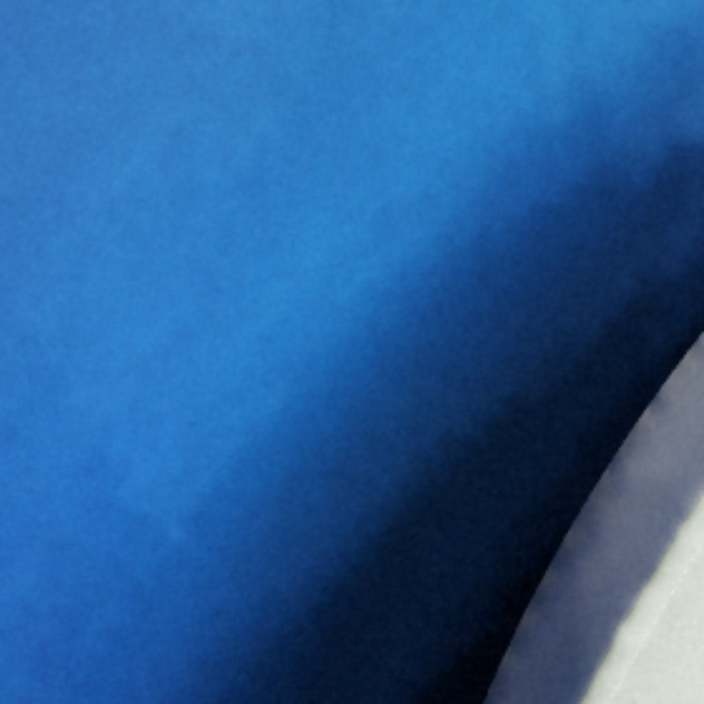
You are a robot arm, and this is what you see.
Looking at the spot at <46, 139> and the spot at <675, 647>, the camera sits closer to the spot at <46, 139>.
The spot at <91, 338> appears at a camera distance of 13 cm.
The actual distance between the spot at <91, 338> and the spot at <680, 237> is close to 5 cm.
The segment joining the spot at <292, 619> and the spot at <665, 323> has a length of 4 cm.
